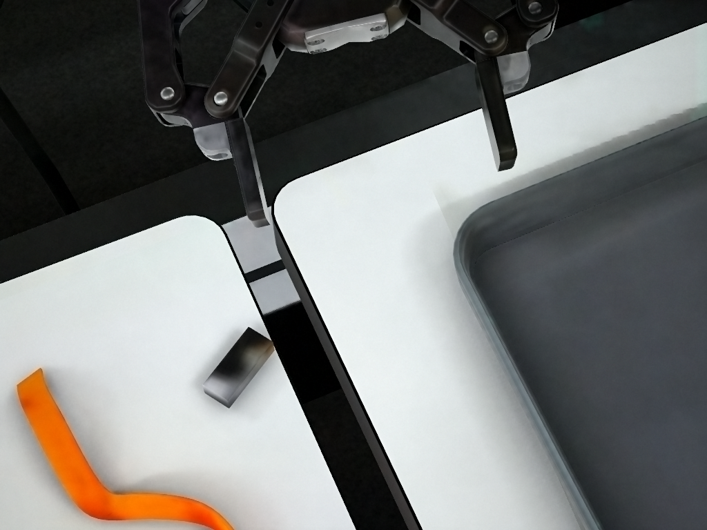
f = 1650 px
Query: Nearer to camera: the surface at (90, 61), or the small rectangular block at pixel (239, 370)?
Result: the small rectangular block at pixel (239, 370)
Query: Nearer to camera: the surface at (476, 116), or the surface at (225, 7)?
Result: the surface at (476, 116)
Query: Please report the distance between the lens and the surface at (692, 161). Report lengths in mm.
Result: around 718 mm
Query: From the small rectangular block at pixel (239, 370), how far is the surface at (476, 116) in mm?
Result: around 160 mm
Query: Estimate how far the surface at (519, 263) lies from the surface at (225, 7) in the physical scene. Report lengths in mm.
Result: around 1072 mm
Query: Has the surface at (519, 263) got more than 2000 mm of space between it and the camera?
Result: no
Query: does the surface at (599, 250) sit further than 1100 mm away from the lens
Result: no
